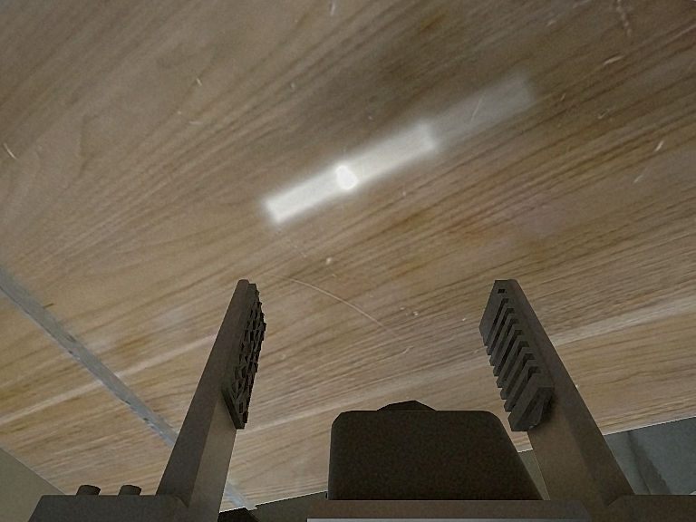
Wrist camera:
<question>which one closer to camera, point (x=403, y=46) or point (x=622, y=394)?</question>
<answer>point (x=403, y=46)</answer>
<question>Camera distance of point (x=314, y=46) in millimetres? Leave out the unit.</question>
<answer>199</answer>
<question>Please compute the straight-line distance between point (x=21, y=468) and point (x=37, y=89). Measure in millimetres. Leave out the unit.</question>
<answer>1662</answer>
<question>Distance of point (x=37, y=89) from the lens in millimetres? Leave out the unit.</question>
<answer>228</answer>
<question>Point (x=21, y=468): how much farther than point (x=13, y=39) in millimetres? Leave out the unit.</question>
<answer>1119</answer>
<question>Give the depth of point (x=462, y=82) relative to the camera. Measure in millimetres. Leave out the unit.</question>
<answer>200</answer>
